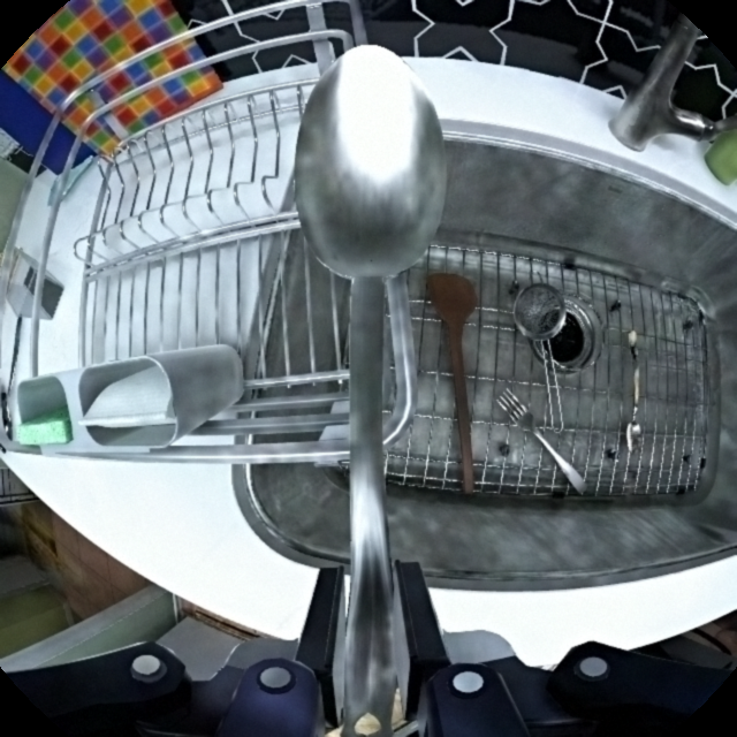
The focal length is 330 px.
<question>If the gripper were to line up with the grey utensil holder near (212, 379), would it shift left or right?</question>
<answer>left</answer>
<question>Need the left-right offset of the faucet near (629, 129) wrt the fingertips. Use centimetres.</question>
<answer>right 28.1 centimetres</answer>
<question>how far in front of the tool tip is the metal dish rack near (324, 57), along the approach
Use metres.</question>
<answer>about 0.124 metres</answer>
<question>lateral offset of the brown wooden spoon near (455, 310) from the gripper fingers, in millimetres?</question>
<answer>right 120 millimetres</answer>
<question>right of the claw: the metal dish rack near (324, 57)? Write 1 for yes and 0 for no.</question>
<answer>0</answer>
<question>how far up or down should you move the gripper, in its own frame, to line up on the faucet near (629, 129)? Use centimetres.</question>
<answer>up 32.7 centimetres</answer>
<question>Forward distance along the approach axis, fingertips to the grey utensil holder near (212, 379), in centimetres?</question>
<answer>about 10.3 centimetres</answer>
